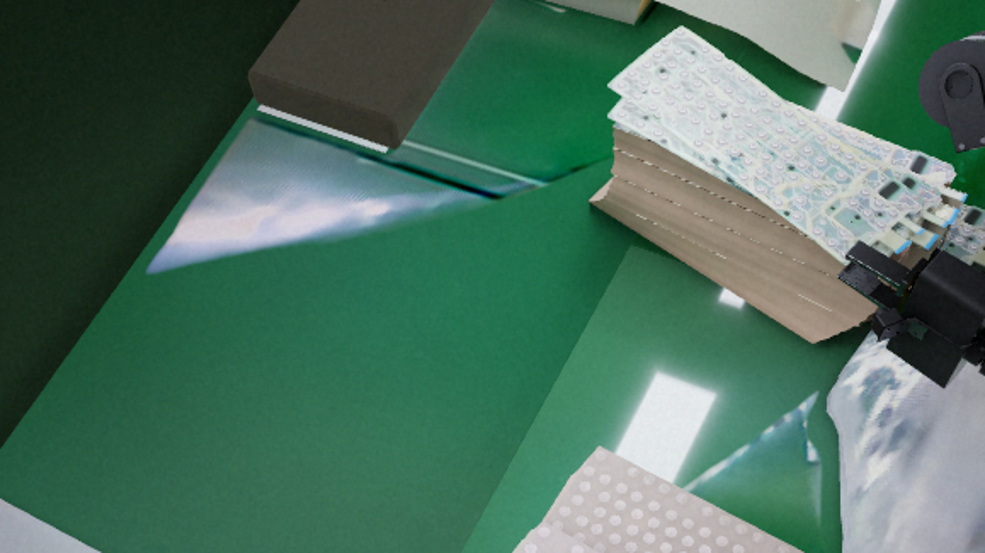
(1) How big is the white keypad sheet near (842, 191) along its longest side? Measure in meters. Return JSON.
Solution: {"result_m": 0.37}
